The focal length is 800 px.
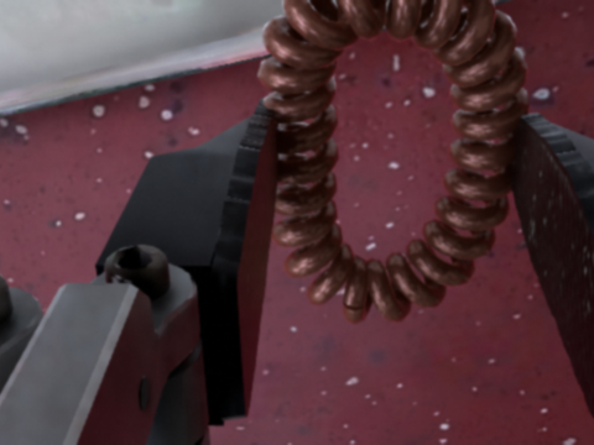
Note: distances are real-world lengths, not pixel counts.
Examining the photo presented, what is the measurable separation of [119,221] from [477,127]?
5.9 centimetres

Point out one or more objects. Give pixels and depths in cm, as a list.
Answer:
- brown spiral hair tie (295, 51): 11.2 cm

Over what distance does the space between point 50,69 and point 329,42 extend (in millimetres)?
128

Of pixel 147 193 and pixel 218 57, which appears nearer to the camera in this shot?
pixel 147 193

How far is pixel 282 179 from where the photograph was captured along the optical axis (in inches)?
4.95

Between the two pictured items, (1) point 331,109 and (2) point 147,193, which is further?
(1) point 331,109

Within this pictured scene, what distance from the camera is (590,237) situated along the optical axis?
8.5cm

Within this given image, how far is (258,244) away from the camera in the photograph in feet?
0.316

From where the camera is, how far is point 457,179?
4.97 inches

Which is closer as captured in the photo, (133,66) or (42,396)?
(42,396)

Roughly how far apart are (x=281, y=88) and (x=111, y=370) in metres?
0.072

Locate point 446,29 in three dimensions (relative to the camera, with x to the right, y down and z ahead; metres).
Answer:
(0.020, -0.026, 0.107)

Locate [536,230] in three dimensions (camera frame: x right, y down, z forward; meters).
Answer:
(0.032, 0.001, 0.109)

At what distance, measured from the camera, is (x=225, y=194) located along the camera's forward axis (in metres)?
0.089

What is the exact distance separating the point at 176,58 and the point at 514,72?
101 mm

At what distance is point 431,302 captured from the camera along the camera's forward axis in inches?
5.31

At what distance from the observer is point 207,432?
79 mm

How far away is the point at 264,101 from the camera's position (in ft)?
0.403
